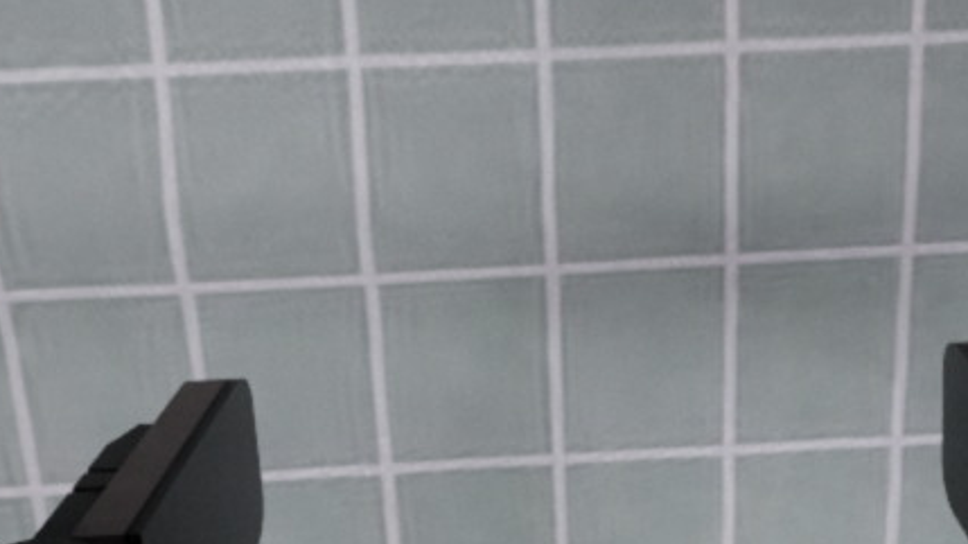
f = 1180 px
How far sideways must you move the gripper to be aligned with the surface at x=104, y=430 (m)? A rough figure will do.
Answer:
Left 0.11 meters.
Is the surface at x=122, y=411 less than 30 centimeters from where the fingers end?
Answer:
Yes.
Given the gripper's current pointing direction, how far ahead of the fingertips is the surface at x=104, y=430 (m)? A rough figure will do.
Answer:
About 0.10 meters.
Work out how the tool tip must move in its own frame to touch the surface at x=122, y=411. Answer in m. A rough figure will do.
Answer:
Left 0.10 meters, down 0.05 meters, forward 0.10 meters.
